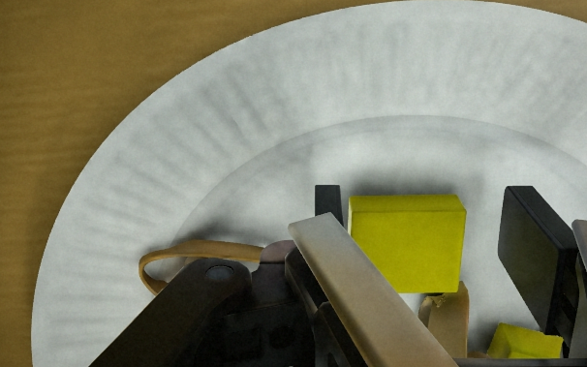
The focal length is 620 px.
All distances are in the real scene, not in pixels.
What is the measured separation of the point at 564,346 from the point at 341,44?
8.3 cm

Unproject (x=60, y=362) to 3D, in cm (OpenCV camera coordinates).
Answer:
(-6.8, 5.3, 18.3)

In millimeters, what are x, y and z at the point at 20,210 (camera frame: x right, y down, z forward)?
(-84, 8, 190)

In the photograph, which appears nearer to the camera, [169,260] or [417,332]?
[417,332]

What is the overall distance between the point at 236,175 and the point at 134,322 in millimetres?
75

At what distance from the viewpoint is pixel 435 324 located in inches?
7.57

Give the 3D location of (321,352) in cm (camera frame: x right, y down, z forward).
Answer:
(0.5, 2.8, 10.3)

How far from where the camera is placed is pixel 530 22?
0.143m

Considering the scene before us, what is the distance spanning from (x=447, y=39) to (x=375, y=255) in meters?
0.065

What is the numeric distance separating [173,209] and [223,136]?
0.027m

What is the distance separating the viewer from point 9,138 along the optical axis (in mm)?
182

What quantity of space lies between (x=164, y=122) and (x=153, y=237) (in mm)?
37

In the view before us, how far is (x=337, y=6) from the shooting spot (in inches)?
6.56

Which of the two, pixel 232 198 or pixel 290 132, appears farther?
pixel 232 198

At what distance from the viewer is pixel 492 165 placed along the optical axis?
0.596 ft

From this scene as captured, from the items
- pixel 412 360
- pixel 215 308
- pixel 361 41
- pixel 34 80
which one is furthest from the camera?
pixel 34 80

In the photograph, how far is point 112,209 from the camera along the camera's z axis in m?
0.166

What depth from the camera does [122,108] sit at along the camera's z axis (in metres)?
0.178

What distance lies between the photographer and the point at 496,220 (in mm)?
188

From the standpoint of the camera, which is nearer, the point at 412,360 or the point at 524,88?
the point at 412,360

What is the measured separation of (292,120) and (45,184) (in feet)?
0.265

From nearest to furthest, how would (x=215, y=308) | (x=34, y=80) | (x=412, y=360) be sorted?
(x=412, y=360) < (x=215, y=308) < (x=34, y=80)

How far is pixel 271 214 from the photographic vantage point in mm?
188
